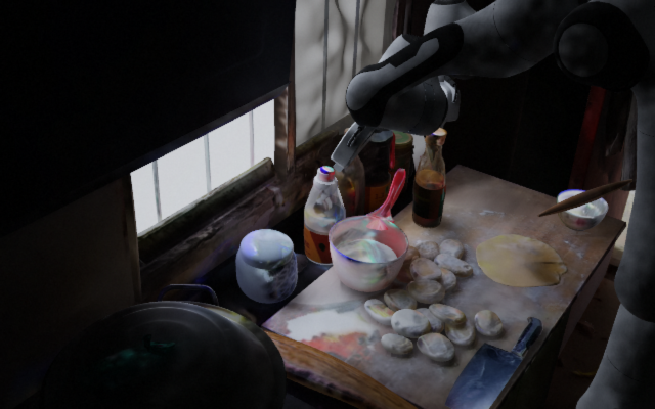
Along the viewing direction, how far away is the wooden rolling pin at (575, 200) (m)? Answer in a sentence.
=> The camera's distance to the wooden rolling pin at (575, 200) comes out to 1.69 metres.
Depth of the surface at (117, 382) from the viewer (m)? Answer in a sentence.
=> The z-distance from the camera to the surface at (117, 382) is 1.00 metres.
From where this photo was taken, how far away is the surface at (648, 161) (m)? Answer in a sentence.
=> The estimated depth of the surface at (648, 161) from the camera is 0.98 metres.
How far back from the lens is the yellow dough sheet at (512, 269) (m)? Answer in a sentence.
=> The camera is separated from the yellow dough sheet at (512, 269) by 1.59 metres.
